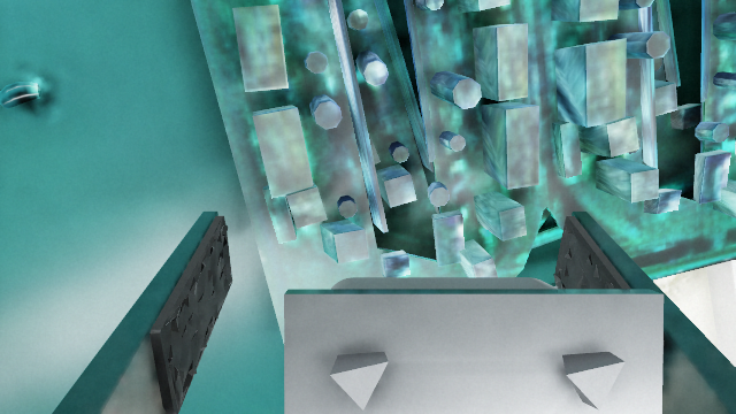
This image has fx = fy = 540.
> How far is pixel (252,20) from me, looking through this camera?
13 cm
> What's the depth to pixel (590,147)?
15 cm
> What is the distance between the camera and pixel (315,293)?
4 cm
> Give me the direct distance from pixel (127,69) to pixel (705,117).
18 cm
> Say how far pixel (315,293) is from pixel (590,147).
14 cm
